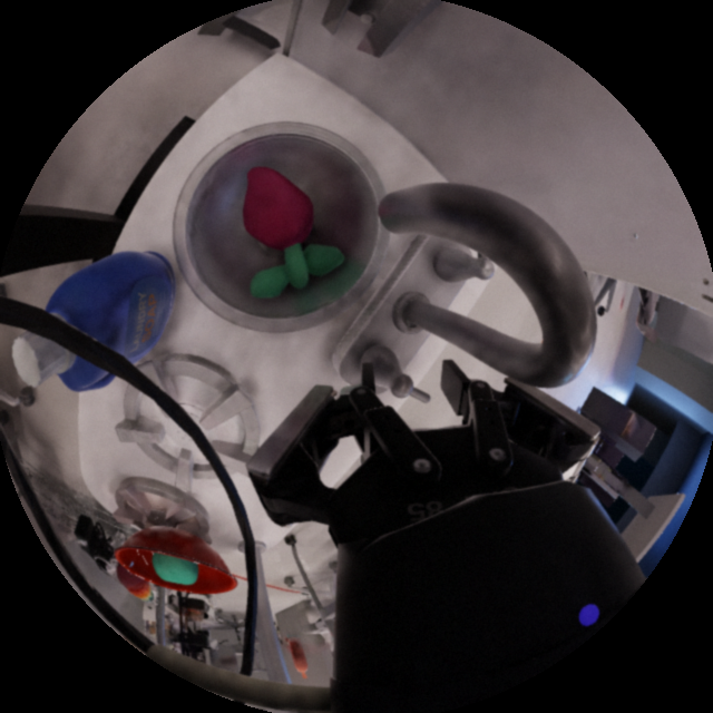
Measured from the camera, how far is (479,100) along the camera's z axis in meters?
0.08

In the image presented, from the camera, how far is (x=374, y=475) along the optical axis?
0.07 metres

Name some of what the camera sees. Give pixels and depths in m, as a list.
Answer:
- toy tap spout [552, 362]: 0.065 m
- toy tap knob [461, 269]: 0.162 m
- pink radish plushie [281, 199]: 0.156 m
- red bowl [142, 545]: 0.135 m

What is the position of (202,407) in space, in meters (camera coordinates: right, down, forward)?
(-0.125, 0.041, 0.175)

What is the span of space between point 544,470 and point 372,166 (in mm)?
213

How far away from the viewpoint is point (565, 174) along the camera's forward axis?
3.38 inches

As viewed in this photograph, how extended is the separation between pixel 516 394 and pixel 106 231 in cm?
62.3

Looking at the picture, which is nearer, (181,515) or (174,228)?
(174,228)

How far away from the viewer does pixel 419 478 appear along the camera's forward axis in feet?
0.21

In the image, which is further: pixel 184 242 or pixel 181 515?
pixel 181 515

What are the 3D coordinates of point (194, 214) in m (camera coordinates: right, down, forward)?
(-0.120, -0.105, 0.139)

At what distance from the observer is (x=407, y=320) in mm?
195

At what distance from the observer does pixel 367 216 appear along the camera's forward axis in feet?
0.62

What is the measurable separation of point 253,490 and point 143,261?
0.813 feet

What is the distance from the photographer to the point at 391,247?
0.19 meters

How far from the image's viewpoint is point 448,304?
8.06 inches

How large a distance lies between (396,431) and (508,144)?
0.18m

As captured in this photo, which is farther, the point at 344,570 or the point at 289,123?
the point at 289,123
